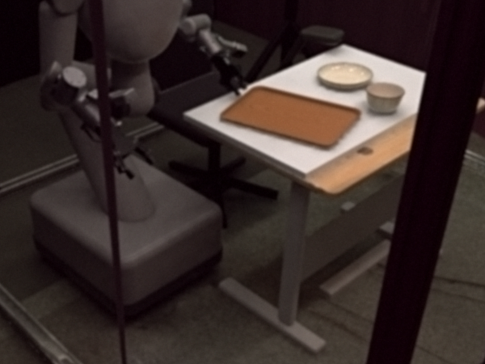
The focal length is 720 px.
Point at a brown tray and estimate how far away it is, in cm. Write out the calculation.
Position in the image: (293, 114)
Edge pixels: (234, 102), (347, 129)
Apparent size = √((347 - 234)² + (129 - 102)²) = 116 px
Physical size ≈ 37.1 cm
Distance from the camera = focal length × physical size / apparent size = 720 × 37.1 / 116 = 230.3 cm
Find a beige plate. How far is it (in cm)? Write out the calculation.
Position in the image: (348, 77)
Edge pixels: (317, 75), (373, 75)
Apparent size = 373 - 317 = 56 px
Physical size ≈ 18.2 cm
Distance from the camera = focal length × physical size / apparent size = 720 × 18.2 / 56 = 234.0 cm
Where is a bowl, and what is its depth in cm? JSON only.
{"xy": [389, 102], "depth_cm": 219.7}
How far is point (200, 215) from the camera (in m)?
2.455
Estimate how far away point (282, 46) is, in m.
3.770
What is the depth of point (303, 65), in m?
2.548
